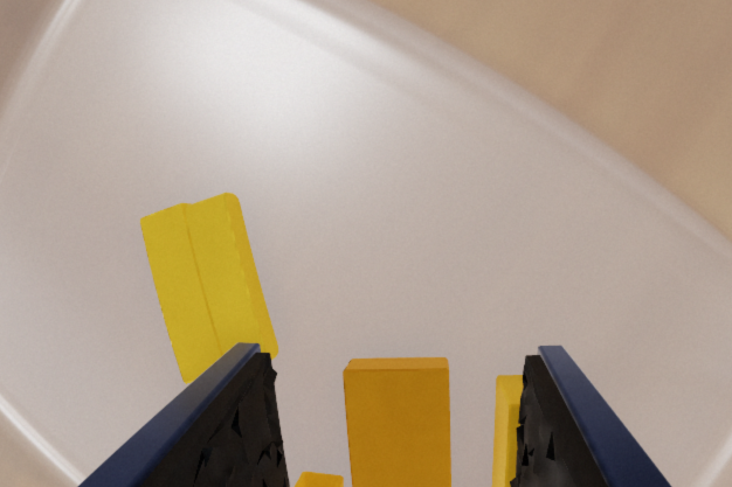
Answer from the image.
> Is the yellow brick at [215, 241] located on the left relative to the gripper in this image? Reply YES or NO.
YES
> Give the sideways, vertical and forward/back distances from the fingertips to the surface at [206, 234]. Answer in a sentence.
Move the gripper 1.6 inches to the left, 1.0 inches up and 1.1 inches forward.
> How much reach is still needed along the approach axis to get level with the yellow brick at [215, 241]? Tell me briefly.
1.1 inches from the fingertips.
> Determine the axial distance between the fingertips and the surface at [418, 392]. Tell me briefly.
0.8 inches more.
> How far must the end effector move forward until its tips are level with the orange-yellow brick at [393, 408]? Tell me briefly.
Approx. 0.7 inches.
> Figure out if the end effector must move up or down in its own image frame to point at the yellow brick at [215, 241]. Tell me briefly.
Direction: up.
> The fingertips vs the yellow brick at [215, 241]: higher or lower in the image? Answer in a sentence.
In the image, the fingertips appear lower than the yellow brick at [215, 241].
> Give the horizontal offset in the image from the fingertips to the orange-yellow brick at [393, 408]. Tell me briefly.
Just about 0.1 inches to the left.
